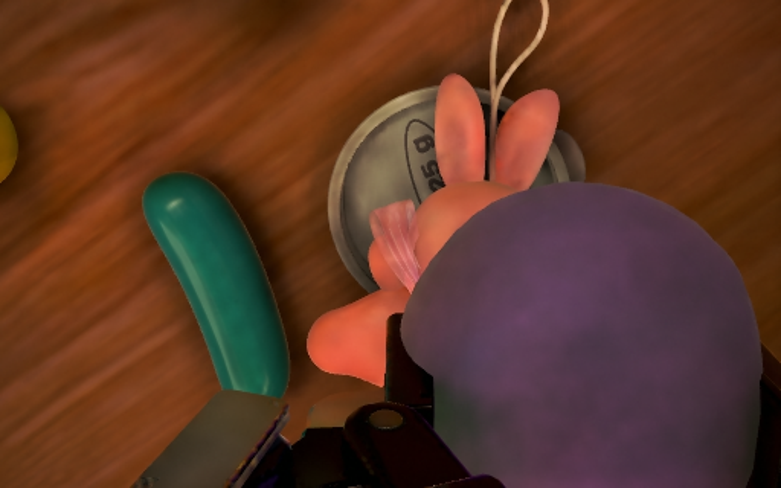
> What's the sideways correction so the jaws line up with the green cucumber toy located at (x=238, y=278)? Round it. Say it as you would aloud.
Seven centimetres left
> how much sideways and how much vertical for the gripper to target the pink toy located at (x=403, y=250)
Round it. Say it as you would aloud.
Three centimetres left; zero centimetres up
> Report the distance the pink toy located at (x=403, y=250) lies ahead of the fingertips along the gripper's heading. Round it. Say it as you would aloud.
Five centimetres
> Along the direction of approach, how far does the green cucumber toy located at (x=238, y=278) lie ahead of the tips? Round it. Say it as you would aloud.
Seven centimetres
